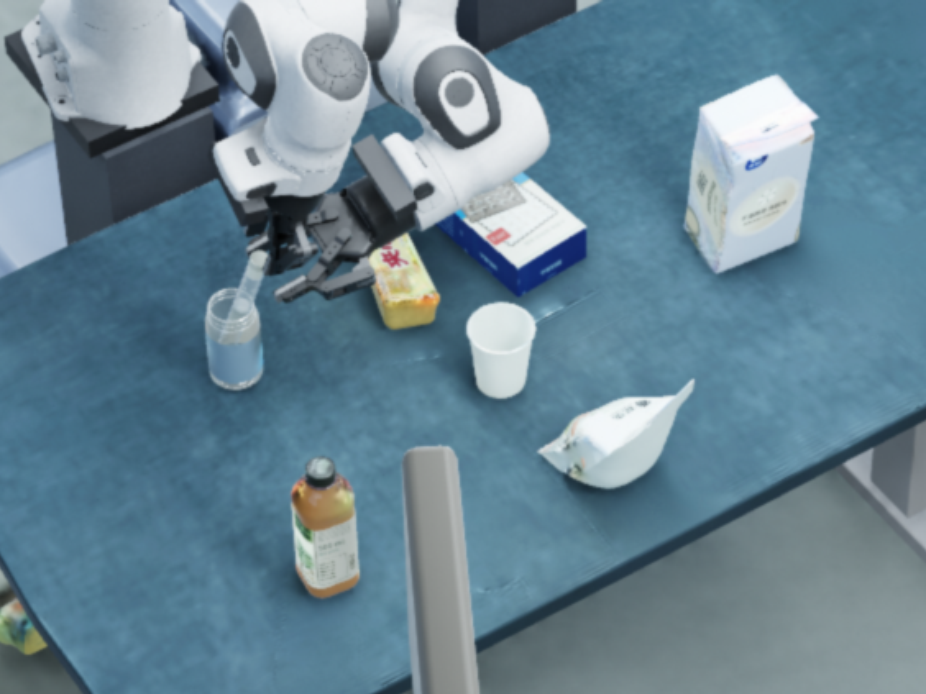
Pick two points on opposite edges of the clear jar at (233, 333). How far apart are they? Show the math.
Actual size ≈ 11.4 cm
Edges: (230, 289), (237, 390)
Apparent size = √((237 - 230)² + (390 - 289)²) = 101 px
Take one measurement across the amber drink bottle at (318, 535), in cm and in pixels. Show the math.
Actual size ≈ 6.7 cm
Edges: (294, 537), (355, 533)
Apparent size = √((355 - 294)² + (537 - 533)²) = 61 px
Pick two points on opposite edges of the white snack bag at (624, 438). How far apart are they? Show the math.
Actual size ≈ 8.5 cm
Edges: (610, 403), (640, 475)
Apparent size = √((640 - 610)² + (475 - 403)²) = 78 px
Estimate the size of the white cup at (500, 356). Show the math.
Actual size ≈ 10.3 cm
Edges: (500, 303), (500, 398)
Apparent size = 398 - 303 = 95 px
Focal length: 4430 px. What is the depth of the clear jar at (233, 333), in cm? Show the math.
Depth = focal length × actual size / apparent size = 4430 × 11.4 / 101 = 500.0 cm
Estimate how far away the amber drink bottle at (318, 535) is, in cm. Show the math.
Depth = focal length × actual size / apparent size = 4430 × 6.7 / 61 = 486.6 cm
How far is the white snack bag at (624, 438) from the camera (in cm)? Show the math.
Depth = focal length × actual size / apparent size = 4430 × 8.5 / 78 = 482.8 cm
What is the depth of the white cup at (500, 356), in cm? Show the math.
Depth = focal length × actual size / apparent size = 4430 × 10.3 / 95 = 480.3 cm
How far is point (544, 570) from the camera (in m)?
4.651
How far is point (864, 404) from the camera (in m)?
4.799
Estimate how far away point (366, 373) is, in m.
4.831
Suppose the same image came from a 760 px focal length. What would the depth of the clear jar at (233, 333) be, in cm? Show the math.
Depth = focal length × actual size / apparent size = 760 × 11.4 / 101 = 85.8 cm
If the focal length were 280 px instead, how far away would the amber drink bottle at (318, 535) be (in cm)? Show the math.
Depth = focal length × actual size / apparent size = 280 × 6.7 / 61 = 30.8 cm
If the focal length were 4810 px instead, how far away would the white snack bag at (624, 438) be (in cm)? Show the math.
Depth = focal length × actual size / apparent size = 4810 × 8.5 / 78 = 524.2 cm
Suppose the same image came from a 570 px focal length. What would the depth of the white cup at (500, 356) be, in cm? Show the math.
Depth = focal length × actual size / apparent size = 570 × 10.3 / 95 = 61.8 cm
